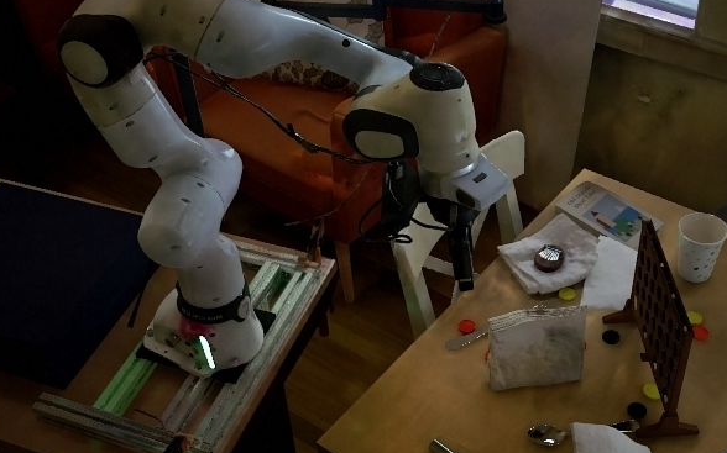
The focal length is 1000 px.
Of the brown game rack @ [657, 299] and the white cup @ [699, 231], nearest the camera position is the brown game rack.
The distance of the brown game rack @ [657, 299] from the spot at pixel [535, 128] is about 144 centimetres.
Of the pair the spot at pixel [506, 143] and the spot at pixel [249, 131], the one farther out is the spot at pixel [249, 131].
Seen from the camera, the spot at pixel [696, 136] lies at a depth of 283 centimetres.
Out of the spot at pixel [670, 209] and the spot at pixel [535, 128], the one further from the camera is the spot at pixel [535, 128].
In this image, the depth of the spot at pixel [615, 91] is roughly 292 centimetres.
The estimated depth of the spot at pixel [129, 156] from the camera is 150 centimetres.
